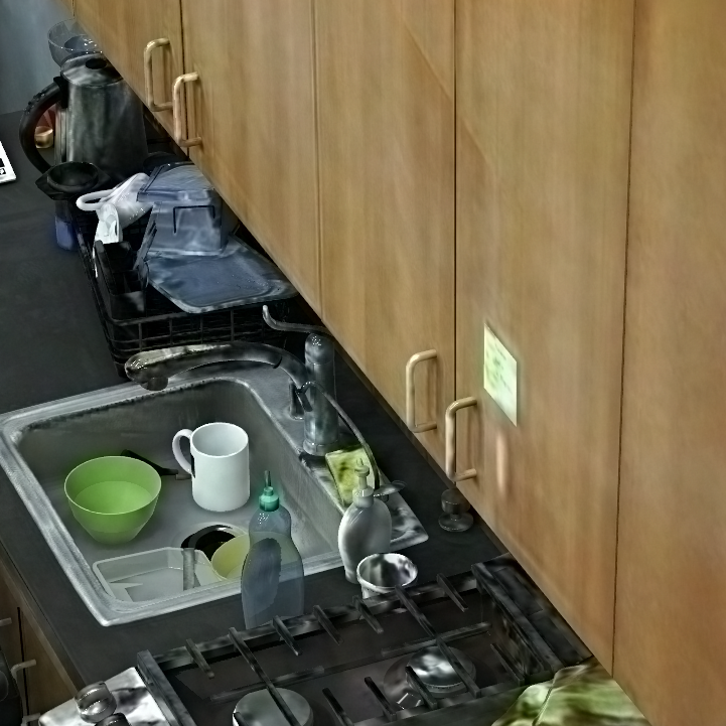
the stove at (294,624) distance from lens: 14 ft
deeper of point (349,60) and the translucent tub at (154,563): the translucent tub at (154,563)
point (501,130) depth from viewpoint: 11 ft
